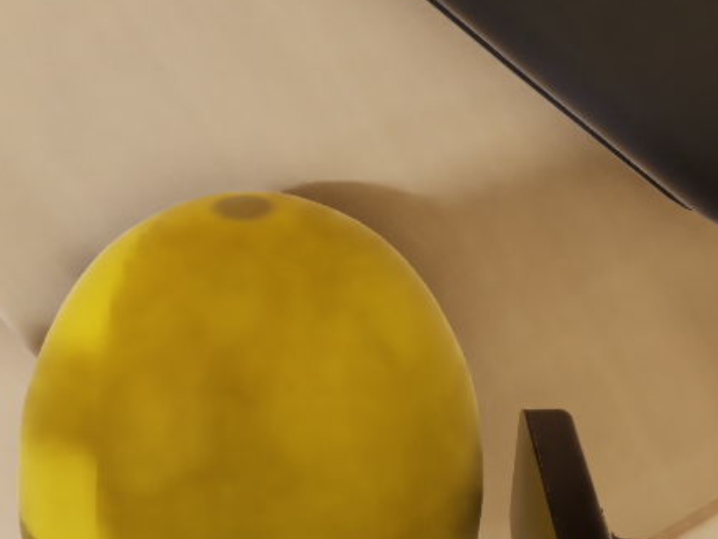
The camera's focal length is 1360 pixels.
| the spot at pixel x=574, y=518 distance from viewpoint | 163 mm |
| the spot at pixel x=206, y=510 depth | 158 mm |
| closer one (the spot at pixel x=178, y=334, the spot at pixel x=319, y=92) | the spot at pixel x=178, y=334 |
| the spot at pixel x=506, y=201 z distance from camera | 216 mm |
| depth to the spot at pixel x=234, y=94 | 195 mm |
| the spot at pixel x=538, y=168 depth from viewpoint | 214 mm |
